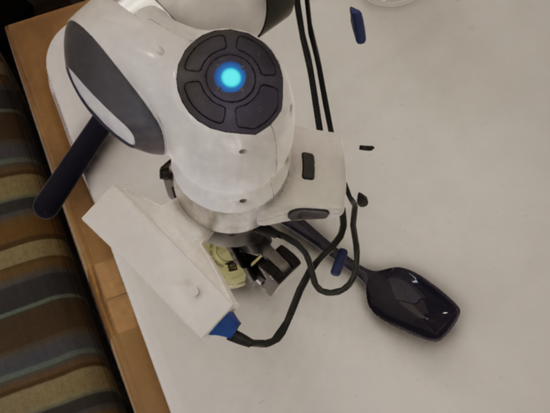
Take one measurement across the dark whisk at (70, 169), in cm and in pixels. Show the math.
Real size ≈ 2.3 cm
Edges: (60, 162), (81, 176)
Apparent size = sqrt((81 - 60)^2 + (176 - 162)^2) = 25 px
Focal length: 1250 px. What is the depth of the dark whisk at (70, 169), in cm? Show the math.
Distance = focal length * real size / apparent size = 1250 * 2.3 / 25 = 115.0 cm
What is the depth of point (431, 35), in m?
1.227
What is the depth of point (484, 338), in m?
1.121
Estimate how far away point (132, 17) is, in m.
0.839
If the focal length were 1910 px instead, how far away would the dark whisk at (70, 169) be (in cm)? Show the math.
Distance = focal length * real size / apparent size = 1910 * 2.3 / 25 = 175.7 cm
